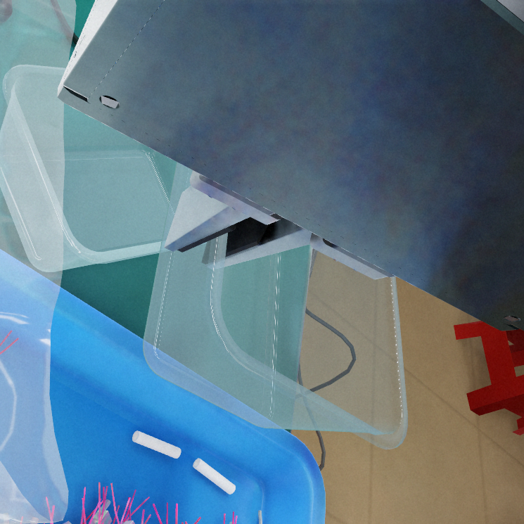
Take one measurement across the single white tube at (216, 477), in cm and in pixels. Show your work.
Physical size ~ 3.2 cm
Edge pixels: (194, 461), (234, 491)
Size in pixels = sqrt((234 - 194)**2 + (491 - 461)**2) = 50 px
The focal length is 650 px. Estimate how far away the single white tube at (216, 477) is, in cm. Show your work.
Distance = focal length * physical size / size in pixels = 650 * 3.2 / 50 = 41.6 cm
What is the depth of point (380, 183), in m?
0.14
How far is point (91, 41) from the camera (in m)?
0.12
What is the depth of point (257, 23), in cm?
10.4
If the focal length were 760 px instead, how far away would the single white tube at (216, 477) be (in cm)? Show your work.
Distance = focal length * physical size / size in pixels = 760 * 3.2 / 50 = 48.6 cm
